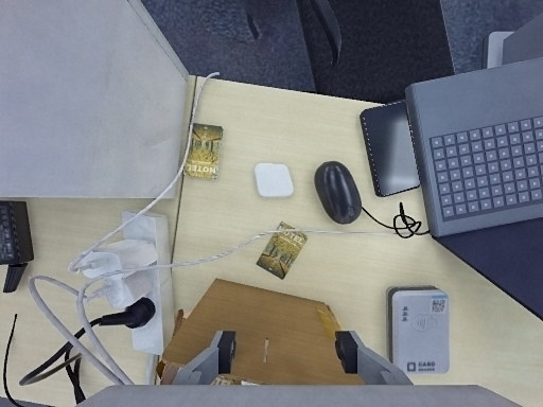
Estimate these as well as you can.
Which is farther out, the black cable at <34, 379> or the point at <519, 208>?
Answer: The point at <519, 208>
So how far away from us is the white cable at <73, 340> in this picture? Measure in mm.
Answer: Roughly 142 millimeters
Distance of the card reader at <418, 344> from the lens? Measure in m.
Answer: Roughly 0.248 meters
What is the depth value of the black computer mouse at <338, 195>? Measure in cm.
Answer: Roughly 23.4 centimeters
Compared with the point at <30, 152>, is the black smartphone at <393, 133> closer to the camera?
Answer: No
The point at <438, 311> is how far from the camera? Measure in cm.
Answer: Roughly 24.7 centimeters
